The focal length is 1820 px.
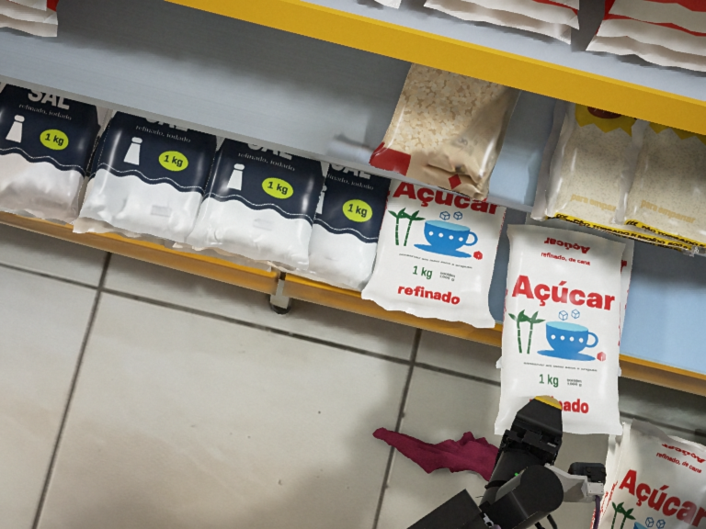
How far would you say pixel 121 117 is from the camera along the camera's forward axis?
87.43 inches

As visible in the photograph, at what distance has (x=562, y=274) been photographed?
7.403 ft

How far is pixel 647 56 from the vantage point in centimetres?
171.5

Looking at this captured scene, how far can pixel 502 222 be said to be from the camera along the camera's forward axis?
7.444 feet

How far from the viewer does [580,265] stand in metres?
2.261

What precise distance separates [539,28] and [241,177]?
0.598 m

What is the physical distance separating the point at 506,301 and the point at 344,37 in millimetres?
611

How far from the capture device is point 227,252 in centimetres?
224.9

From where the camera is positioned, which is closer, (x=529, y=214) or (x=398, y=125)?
(x=398, y=125)

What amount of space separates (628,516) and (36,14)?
3.121 ft

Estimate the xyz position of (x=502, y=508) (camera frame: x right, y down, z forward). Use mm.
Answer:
(168, 274, 2045)

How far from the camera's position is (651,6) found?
162.7cm

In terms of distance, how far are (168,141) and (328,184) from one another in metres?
0.203

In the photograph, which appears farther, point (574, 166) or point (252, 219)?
point (252, 219)

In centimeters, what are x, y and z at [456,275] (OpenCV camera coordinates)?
(12.7, 1.4, 223.4)

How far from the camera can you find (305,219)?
87.03 inches

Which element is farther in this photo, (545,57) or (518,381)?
(518,381)

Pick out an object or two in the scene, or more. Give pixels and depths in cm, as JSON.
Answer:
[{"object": "dark magenta cloth", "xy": [469, 452], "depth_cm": 246.1}, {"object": "white sugar bag", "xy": [538, 332], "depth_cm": 224.6}]
